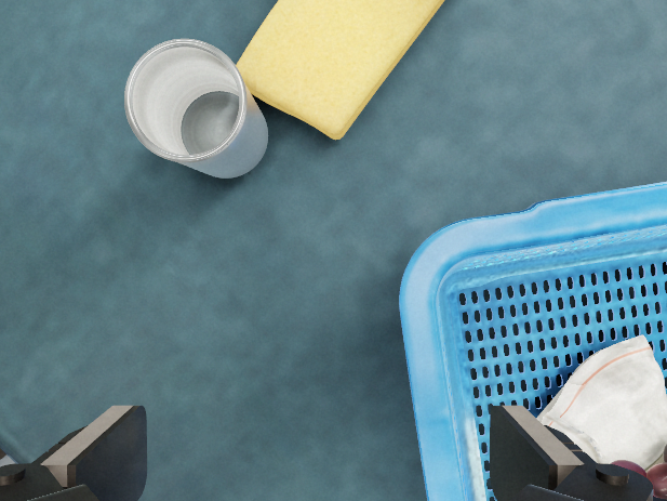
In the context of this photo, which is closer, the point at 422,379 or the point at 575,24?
the point at 422,379

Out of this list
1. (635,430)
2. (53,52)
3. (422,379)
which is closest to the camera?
(422,379)

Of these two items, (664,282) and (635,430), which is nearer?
(635,430)

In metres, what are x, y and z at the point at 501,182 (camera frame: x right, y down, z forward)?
(0.105, -0.043, 0.345)

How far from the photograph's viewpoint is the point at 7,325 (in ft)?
1.136

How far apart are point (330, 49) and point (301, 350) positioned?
181mm

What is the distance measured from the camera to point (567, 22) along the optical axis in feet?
1.118

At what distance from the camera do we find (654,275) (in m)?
0.349

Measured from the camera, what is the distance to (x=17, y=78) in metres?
0.339

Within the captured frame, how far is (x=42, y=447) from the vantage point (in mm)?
350

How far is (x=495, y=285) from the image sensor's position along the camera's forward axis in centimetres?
34.3

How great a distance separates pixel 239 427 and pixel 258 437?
14 mm

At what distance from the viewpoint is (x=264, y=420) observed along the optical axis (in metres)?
0.351

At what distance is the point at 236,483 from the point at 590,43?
1.162ft

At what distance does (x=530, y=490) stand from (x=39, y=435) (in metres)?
0.356

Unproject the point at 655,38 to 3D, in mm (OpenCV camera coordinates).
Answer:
(199, -131, 342)

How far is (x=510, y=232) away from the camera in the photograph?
24.0cm
